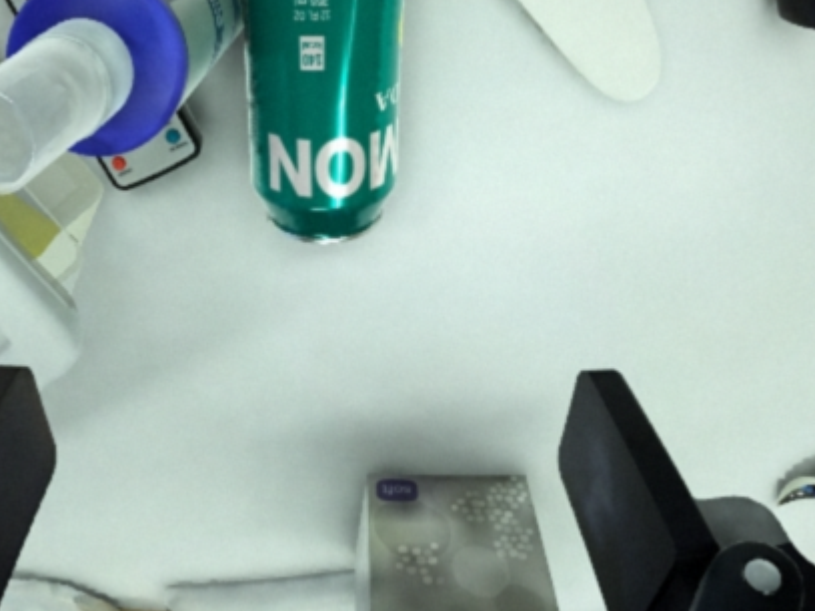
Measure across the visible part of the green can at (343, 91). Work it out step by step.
Physical span ≈ 6.0 cm
Opposite edges: (246, 91), (397, 91)
Apparent span = 397 - 246 = 151 px
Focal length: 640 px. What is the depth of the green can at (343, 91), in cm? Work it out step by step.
Distance from the camera = focal length × physical span / apparent span = 640 × 6.0 / 151 = 25.4 cm
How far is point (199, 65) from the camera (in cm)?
17.1
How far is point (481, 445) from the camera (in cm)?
41.1
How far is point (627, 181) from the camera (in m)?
0.31
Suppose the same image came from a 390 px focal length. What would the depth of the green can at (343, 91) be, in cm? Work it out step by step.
Distance from the camera = focal length × physical span / apparent span = 390 × 6.0 / 151 = 15.5 cm
